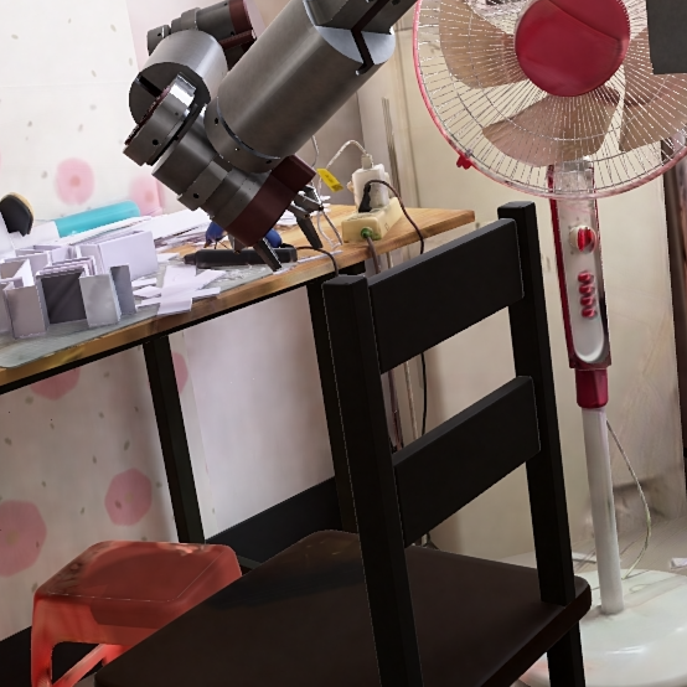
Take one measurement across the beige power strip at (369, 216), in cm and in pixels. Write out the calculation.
Real size ≈ 5.3 cm
Edges: (358, 209), (389, 230)
Size in pixels = √((389 - 358)² + (230 - 209)²) = 37 px
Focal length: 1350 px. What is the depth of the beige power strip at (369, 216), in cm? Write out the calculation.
Distance = focal length × real size / size in pixels = 1350 × 5.3 / 37 = 193.4 cm
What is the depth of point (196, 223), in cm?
208.0
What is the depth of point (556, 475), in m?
1.366
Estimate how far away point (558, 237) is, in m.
1.954
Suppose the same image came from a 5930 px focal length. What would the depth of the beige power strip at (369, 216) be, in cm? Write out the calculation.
Distance = focal length × real size / size in pixels = 5930 × 5.3 / 37 = 849.4 cm
